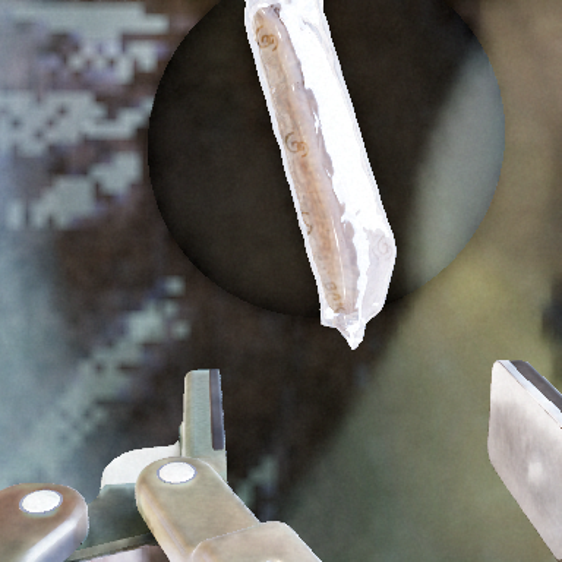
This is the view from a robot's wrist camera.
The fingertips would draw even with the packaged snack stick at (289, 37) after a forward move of 7.9 inches.
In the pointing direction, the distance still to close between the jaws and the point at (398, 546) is 3.1 inches.
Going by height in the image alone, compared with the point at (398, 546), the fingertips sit higher.
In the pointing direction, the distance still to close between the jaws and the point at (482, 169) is 8.9 inches.
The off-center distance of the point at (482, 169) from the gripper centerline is 4.0 inches right.
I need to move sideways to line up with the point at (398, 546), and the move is 1.4 inches right.
